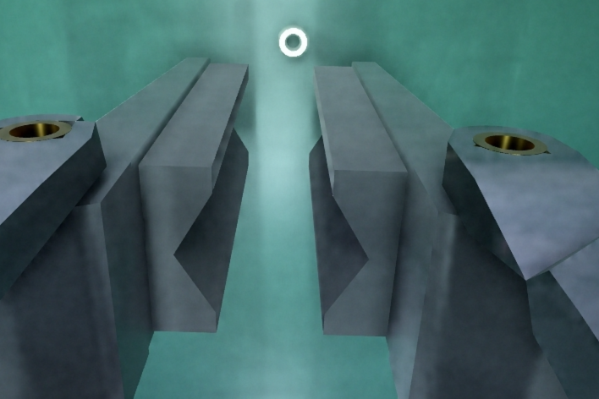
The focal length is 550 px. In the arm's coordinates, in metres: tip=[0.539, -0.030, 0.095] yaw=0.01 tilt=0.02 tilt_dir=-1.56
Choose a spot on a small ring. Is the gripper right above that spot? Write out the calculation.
Small ring: pixel (294, 52)
Going straight down, the gripper lands at: (280, 101)
Error right in the image ≈ 0.003 m
Error up in the image ≈ 0.011 m
Image right, in the arm's axes = (cos(yaw), sin(yaw)) = (cos(0.01), sin(0.01)) = (1.000, 0.010)
Image up, in the arm's axes = (-sin(yaw), cos(yaw)) = (-0.010, 1.000)
Move = error right × image right + error up × image up = 0.003 × (1.000, 0.010) + 0.011 × (-0.010, 1.000) = (0.003, 0.011) m
Target = tip + move = (0.539, -0.030) + (0.003, 0.011) = (0.542, -0.019) m
Length of the move = √(0.003² + 0.011²) = 0.011 m
Lined up (within 0.02 m)? 0.011 < 0.02, so yes
